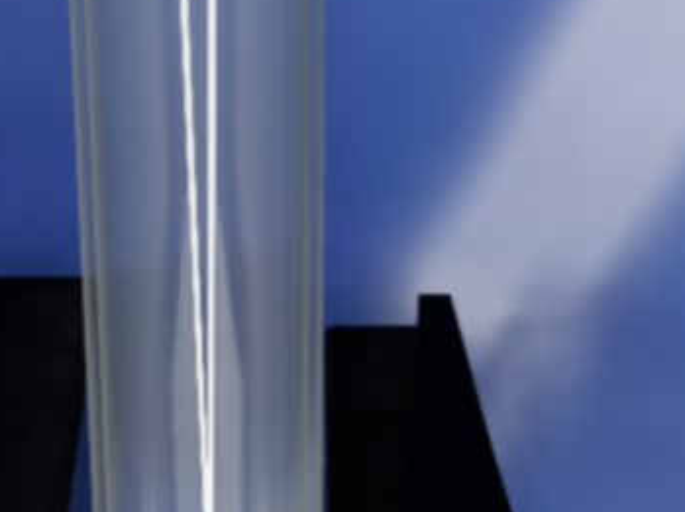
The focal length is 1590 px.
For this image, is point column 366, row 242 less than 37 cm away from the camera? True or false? True.
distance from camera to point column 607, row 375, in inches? ~6.3 in.
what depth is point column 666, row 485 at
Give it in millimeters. ~163 mm.
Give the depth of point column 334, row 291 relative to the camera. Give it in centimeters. ~15.5 cm.
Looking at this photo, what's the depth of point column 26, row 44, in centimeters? ~14.5 cm.
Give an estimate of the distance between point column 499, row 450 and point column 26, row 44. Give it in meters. ~0.062 m.
